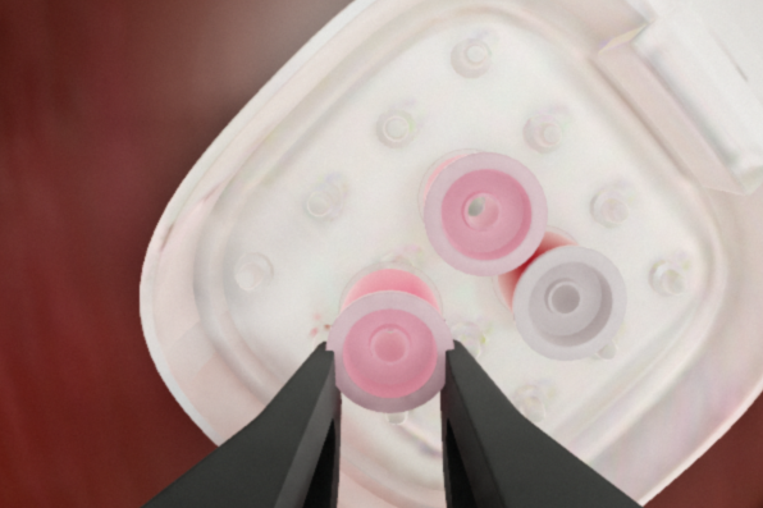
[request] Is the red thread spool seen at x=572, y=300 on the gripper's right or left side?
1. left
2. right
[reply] 2
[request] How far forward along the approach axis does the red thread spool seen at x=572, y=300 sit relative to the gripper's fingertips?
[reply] 1.0 cm
